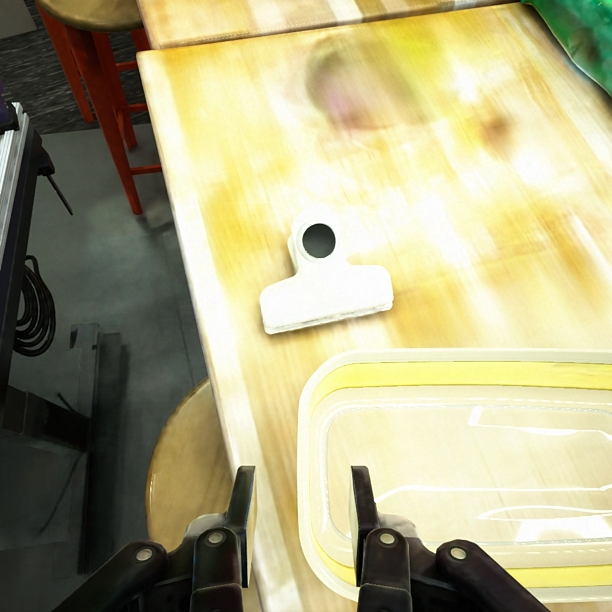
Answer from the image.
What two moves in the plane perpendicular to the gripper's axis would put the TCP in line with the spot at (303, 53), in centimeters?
left: 0.1 centimeters and up: 25.5 centimeters
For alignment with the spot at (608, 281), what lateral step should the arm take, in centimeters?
right: 23.0 centimeters
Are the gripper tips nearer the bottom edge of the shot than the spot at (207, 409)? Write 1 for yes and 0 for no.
1
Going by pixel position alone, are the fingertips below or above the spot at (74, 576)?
above
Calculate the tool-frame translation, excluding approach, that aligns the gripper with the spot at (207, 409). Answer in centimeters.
left: 12.8 centimeters and down: 14.0 centimeters
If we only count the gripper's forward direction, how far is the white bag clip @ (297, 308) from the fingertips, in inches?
4.8 inches
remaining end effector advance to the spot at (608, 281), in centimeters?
17.9 centimeters
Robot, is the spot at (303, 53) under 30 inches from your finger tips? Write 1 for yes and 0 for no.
1
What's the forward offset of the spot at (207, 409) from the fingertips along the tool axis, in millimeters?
392 millimeters
